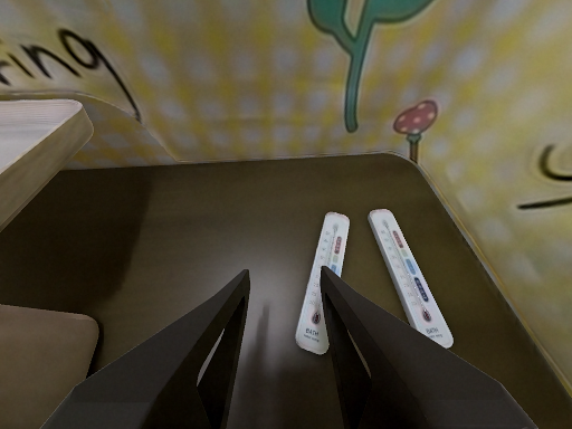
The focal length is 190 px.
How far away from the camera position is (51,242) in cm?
20.6

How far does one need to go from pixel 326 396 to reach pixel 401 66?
32.1 cm

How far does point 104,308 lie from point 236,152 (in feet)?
0.724

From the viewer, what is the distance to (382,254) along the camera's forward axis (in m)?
0.211

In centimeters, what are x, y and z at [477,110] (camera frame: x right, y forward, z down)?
(20.5, 20.0, -11.2)

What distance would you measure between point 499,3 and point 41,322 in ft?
1.418

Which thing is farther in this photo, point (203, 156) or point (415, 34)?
point (203, 156)

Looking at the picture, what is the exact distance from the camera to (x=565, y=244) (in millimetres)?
136

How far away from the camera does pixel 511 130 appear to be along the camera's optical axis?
0.550ft

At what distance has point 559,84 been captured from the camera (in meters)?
0.137

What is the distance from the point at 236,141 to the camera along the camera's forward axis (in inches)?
9.79

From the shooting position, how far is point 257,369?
0.156 m

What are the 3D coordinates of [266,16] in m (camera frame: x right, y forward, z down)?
(-0.016, 0.154, -0.163)

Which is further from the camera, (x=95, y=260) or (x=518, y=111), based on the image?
(x=95, y=260)

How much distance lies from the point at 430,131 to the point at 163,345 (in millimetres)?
344

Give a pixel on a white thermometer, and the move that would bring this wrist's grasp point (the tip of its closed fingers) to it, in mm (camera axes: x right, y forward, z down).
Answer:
(407, 282), offset (124, 79, 32)

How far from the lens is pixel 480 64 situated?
0.618 ft
